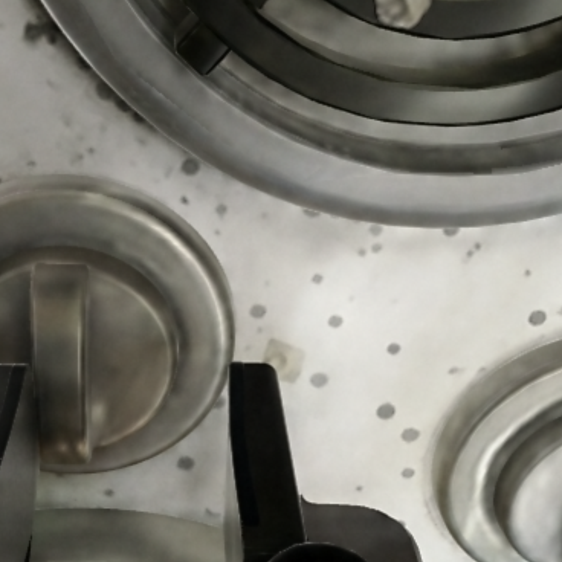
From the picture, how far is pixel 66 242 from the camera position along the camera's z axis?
135mm

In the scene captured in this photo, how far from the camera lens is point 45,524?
0.525ft

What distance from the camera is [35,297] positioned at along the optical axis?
12.6 centimetres

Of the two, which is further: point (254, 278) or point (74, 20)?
point (254, 278)

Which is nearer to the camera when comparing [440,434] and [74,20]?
[74,20]

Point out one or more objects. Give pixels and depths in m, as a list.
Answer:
- hob knob (122, 352): 0.137 m

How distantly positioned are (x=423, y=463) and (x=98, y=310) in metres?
0.07

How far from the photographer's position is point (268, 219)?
0.466 ft

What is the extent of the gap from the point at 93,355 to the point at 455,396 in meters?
0.07

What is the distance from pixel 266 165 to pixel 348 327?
3.8 cm

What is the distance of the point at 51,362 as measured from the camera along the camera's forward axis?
12.7cm

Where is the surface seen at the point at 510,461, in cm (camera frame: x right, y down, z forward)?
(3.9, 3.1, 16.0)

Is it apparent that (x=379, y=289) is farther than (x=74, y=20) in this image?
Yes

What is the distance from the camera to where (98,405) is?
0.14m

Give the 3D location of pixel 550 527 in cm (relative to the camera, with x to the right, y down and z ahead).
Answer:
(4.7, 4.3, 16.2)

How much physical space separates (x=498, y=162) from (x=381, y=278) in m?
0.03

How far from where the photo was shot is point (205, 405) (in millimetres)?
150

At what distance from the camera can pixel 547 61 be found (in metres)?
0.12
